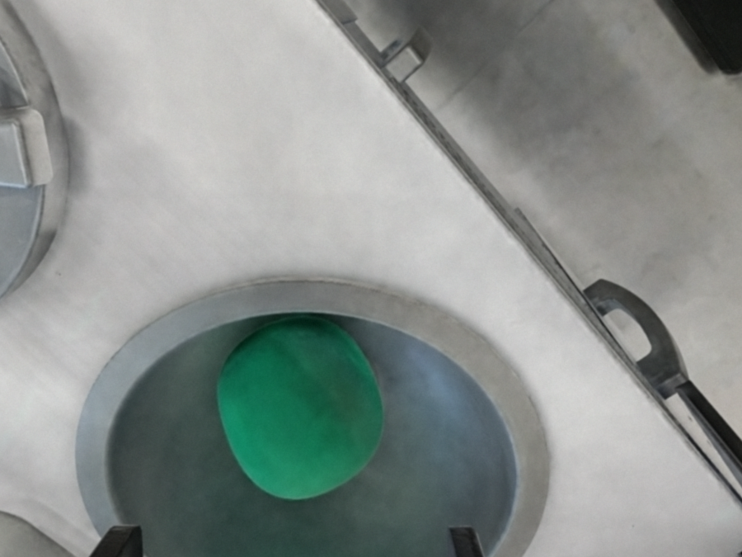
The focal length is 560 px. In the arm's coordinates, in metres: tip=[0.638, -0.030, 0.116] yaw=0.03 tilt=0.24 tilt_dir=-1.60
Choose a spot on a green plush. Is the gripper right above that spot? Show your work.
Green plush: pixel (312, 431)
Going straight down, the gripper lands at: (315, 404)
Error right in the image: about 0.000 m
Error up in the image: about -0.008 m
Image right, in the arm's axes = (cos(yaw), sin(yaw)) = (cos(0.03), sin(0.03)) = (1.000, 0.030)
Image up, in the arm's axes = (-sin(yaw), cos(yaw)) = (-0.030, 1.000)
Move = error right * image right + error up * image up = 0.000 * (1.000, 0.030) + (-0.008) * (-0.030, 1.000) = (0.000, -0.008) m
New position = tip + move = (0.638, -0.030) + (0.000, -0.008) = (0.638, -0.038) m
Length of the move = sqrt(0.000^2 + (-0.008)^2) = 0.008 m
Lined up (within 0.02 m)? 0.008 < 0.02, so yes
